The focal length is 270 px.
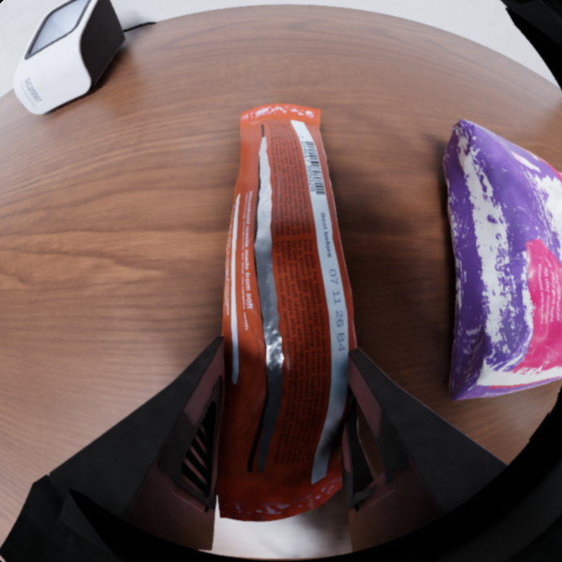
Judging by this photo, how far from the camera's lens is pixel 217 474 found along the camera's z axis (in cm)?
7.5

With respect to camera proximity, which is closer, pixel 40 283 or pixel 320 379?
pixel 320 379

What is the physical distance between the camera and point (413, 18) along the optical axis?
0.220m

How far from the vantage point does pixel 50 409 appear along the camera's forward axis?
102 millimetres

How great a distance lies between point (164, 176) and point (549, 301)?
199mm

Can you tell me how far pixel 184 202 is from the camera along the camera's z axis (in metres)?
0.134

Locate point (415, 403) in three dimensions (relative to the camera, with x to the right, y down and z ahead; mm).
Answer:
(31, 29, 54)

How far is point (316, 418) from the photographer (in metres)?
0.080

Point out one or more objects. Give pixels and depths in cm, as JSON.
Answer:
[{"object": "orange snack wrapper", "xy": [305, 318], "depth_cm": 8.3}, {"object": "white barcode scanner", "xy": [78, 56], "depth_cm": 12.7}]

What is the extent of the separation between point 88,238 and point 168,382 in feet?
0.310

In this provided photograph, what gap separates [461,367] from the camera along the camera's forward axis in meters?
0.100

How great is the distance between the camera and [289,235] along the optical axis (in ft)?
0.297

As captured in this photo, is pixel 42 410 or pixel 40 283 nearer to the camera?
pixel 42 410

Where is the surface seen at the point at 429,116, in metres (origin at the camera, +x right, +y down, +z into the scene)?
(0.111, -0.123, 0.157)

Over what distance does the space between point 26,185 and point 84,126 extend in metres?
0.069

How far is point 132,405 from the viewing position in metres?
0.106

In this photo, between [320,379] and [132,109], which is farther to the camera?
[132,109]

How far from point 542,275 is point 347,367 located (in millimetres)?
89
